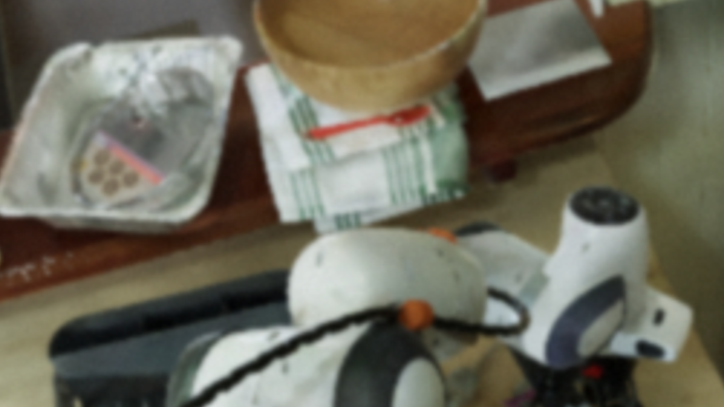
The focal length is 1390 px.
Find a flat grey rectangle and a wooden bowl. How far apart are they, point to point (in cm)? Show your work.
Flat grey rectangle: pixel (532, 53), depth ≈ 177.8 cm
Wooden bowl: pixel (402, 30), depth ≈ 179.4 cm
Offset in the image plane ≈ 17.0 cm
Depth offset = 179.4 - 177.8 = 1.6 cm
Distance = √(offset in the image plane² + depth offset²) = √(17.0² + 1.6²) = 17.1 cm
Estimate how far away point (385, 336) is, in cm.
96.3
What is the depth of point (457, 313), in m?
1.094
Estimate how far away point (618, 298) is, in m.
1.317
